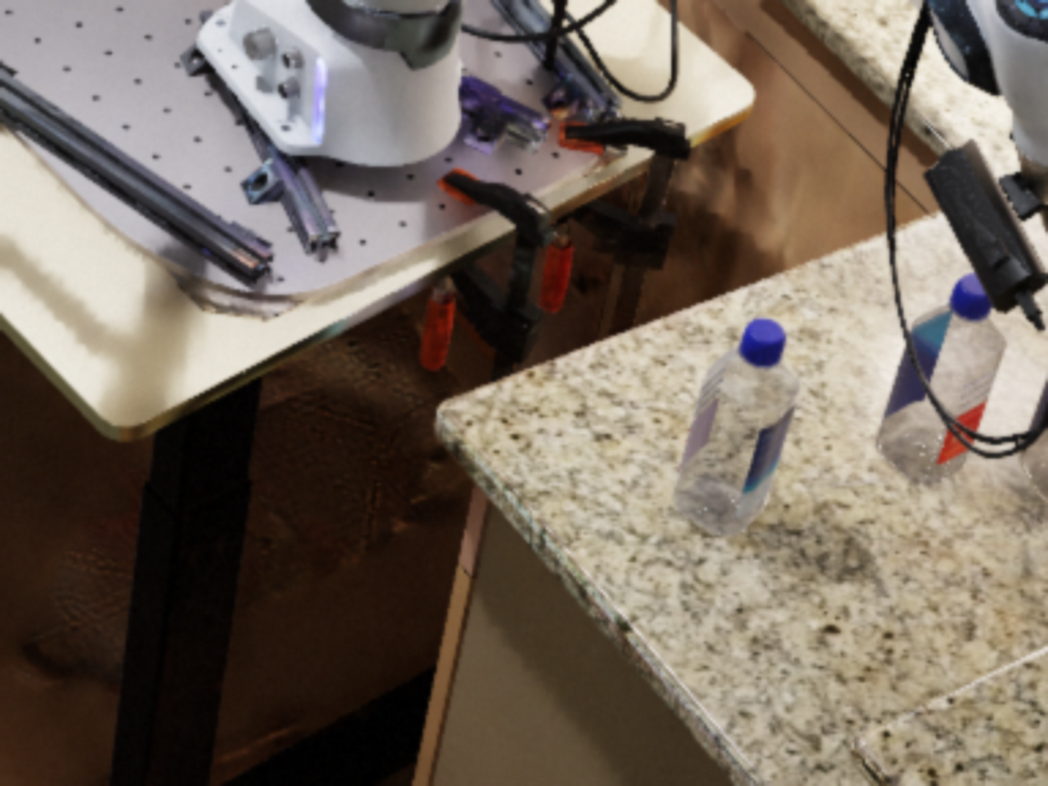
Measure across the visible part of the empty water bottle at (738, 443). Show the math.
Real size: about 7.1 cm
Edge pixels: (687, 429), (780, 455)
Size in pixels = sqrt((780 - 687)^2 + (455 - 429)^2) = 97 px
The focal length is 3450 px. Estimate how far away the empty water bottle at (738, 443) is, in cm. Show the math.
Distance = focal length * real size / size in pixels = 3450 * 7.1 / 97 = 252.5 cm
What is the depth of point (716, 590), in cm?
249.3
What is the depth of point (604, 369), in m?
2.633
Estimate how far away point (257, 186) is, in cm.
270.3
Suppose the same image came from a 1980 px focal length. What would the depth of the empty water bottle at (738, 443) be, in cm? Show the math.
Distance = focal length * real size / size in pixels = 1980 * 7.1 / 97 = 144.9 cm
